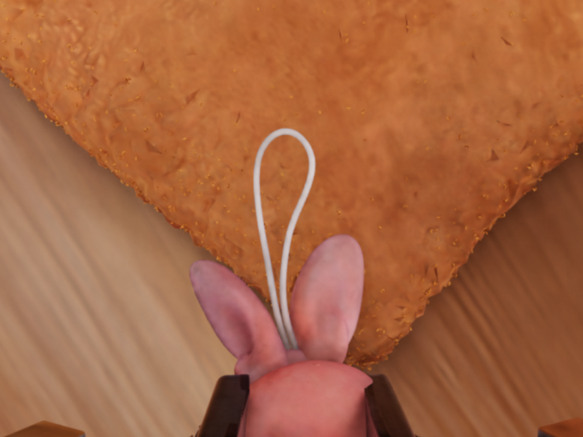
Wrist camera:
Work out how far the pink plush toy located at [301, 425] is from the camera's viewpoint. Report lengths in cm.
11.2 centimeters
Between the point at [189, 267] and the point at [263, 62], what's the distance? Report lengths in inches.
2.8 inches
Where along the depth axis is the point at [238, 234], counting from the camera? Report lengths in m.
0.181 meters
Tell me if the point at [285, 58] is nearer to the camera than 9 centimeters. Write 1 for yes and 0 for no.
0
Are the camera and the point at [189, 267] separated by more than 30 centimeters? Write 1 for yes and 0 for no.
0
